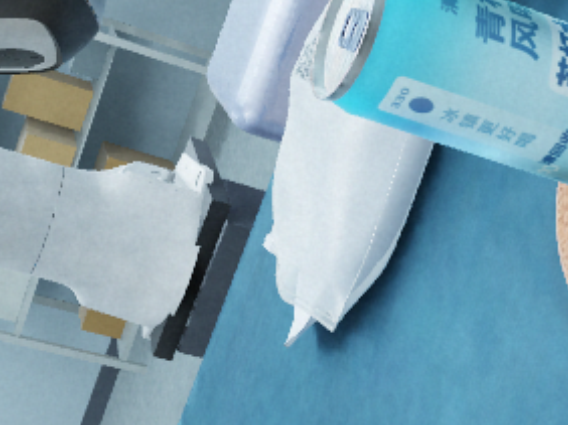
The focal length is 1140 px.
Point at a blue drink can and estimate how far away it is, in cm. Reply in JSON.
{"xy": [560, 97], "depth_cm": 39.2}
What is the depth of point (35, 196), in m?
1.066
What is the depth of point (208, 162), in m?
1.206
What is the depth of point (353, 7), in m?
0.403
